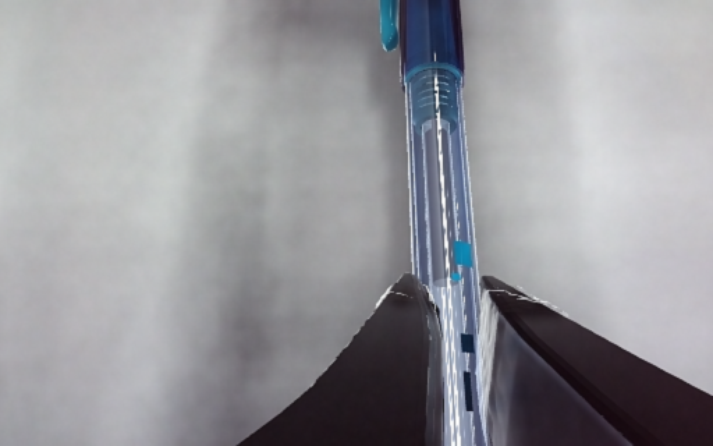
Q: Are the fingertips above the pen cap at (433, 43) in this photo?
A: No.
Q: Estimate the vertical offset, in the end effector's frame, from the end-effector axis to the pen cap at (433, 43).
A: It's 3.6 cm up.
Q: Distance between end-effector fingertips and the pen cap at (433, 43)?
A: Looks like 4.6 cm.
